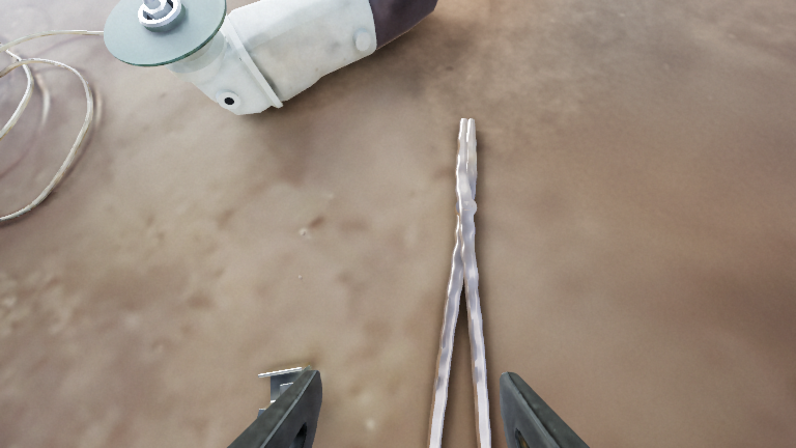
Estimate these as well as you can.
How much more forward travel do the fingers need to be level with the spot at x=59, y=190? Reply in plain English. Roughly 167 millimetres.
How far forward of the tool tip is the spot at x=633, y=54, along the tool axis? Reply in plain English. Roughly 243 millimetres.
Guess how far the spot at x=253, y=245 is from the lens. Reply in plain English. Looks like 221 millimetres.
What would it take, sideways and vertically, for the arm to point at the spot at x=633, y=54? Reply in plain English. The move is 235 millimetres right and 168 millimetres up.
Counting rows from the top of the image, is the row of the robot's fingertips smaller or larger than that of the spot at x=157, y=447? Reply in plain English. The row number is smaller for the robot's fingertips.
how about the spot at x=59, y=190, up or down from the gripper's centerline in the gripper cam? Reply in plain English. That's a move up.
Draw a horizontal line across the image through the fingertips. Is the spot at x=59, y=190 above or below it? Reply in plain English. In the image, the spot at x=59, y=190 is above the fingertips.
